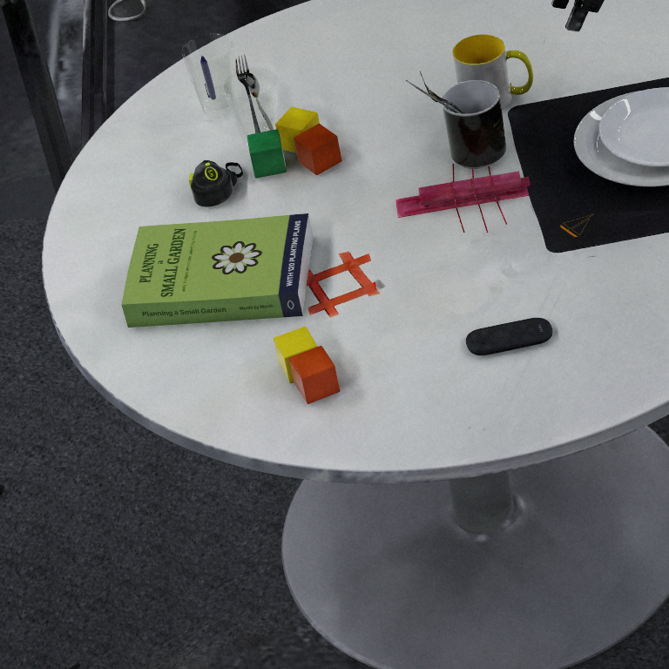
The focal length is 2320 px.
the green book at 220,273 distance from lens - 10.9 feet
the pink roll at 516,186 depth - 11.2 feet
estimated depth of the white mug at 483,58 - 11.9 feet
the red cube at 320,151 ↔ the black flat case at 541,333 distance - 1.8 feet
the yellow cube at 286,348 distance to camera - 10.4 feet
